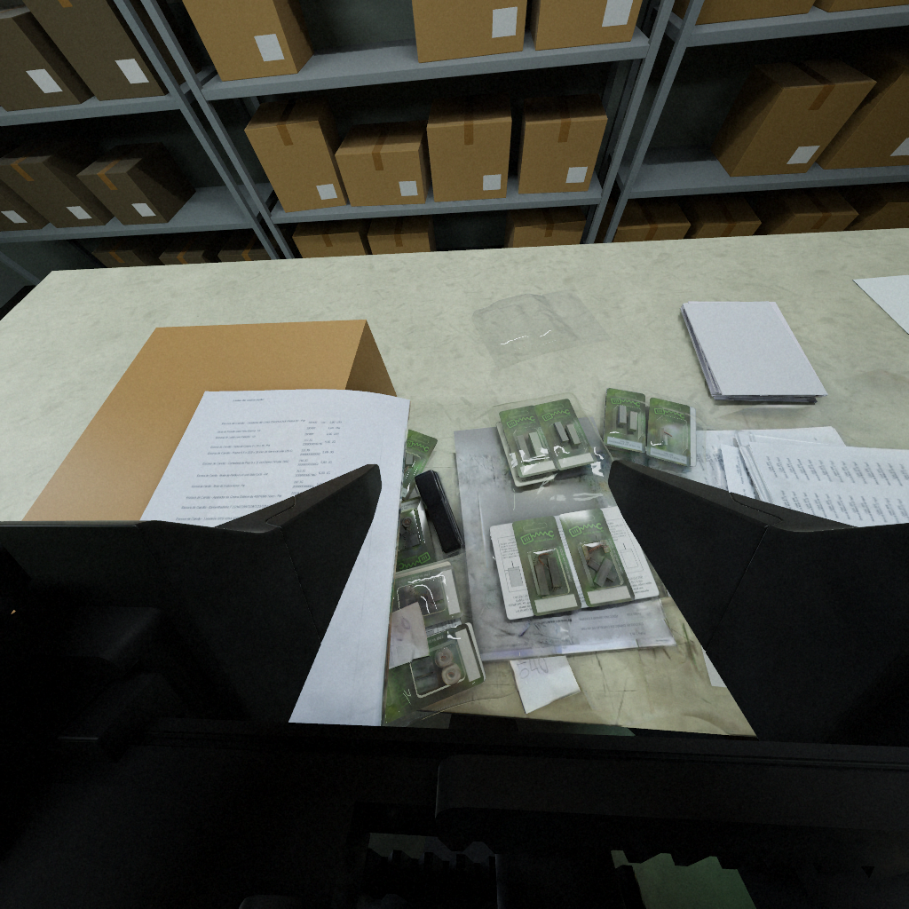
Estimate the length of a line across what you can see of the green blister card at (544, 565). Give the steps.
Actual span ≈ 5.5 cm
Endpoints: (522, 571), (567, 560)
Span in the image = √((567 − 522)² + (571 − 560)²) = 46 px
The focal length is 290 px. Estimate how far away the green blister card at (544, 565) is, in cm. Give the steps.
Distance from the camera = focal length × actual span ÷ span in the image = 290 × 5.5 ÷ 46 = 34.7 cm
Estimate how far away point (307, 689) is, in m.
0.19
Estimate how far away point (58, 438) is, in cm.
49.5
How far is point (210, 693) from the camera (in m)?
0.05
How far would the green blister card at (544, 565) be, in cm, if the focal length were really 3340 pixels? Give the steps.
Distance from the camera = focal length × actual span ÷ span in the image = 3340 × 5.5 ÷ 46 = 399.3 cm
